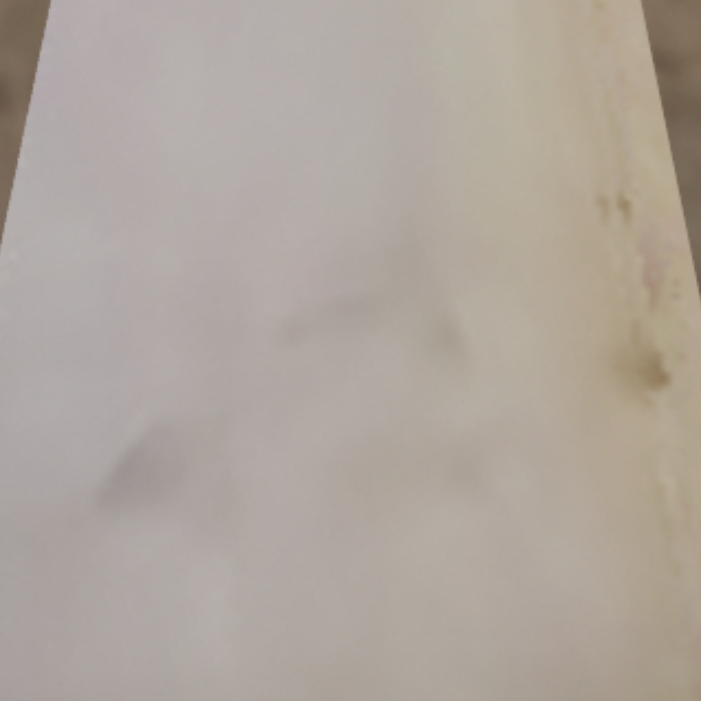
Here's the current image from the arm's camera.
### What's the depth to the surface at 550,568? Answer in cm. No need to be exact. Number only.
9

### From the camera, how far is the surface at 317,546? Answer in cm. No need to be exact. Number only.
9

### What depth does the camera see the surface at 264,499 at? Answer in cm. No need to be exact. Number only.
10

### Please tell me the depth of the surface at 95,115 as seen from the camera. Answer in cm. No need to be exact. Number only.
12

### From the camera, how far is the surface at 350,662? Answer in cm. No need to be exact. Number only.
9

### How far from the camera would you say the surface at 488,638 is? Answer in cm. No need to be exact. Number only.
9

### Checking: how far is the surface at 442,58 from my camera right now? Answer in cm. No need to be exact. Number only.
12

